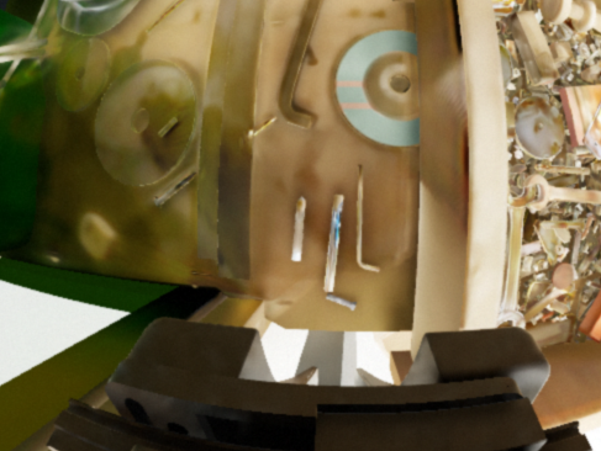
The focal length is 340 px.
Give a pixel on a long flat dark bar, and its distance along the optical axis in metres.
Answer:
(243, 38), 0.250 metres

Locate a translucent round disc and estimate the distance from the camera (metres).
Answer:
(138, 149), 0.272 metres

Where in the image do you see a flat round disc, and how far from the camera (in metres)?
[396,121], 0.237 metres

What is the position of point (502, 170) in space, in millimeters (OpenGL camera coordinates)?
(84, 22, -120)

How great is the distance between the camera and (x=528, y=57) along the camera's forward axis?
169 mm

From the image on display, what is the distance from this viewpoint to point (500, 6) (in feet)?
0.515

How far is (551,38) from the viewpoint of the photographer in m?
0.175

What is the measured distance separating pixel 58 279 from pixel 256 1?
0.333 metres

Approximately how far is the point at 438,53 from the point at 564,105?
0.111 meters

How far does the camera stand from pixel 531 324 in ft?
0.703

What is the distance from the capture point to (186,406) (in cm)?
3.8

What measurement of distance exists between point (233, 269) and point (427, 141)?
0.178m

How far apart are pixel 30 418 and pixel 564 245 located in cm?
33.7

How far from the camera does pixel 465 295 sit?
0.418ft

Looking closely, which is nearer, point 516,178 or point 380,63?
point 516,178

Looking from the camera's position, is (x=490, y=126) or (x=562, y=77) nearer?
(x=490, y=126)

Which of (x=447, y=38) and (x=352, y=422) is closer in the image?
(x=352, y=422)

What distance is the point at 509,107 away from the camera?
175 mm

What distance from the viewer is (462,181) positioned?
0.132 meters

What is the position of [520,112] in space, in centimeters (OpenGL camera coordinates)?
(14.7, 7.6, -18.3)
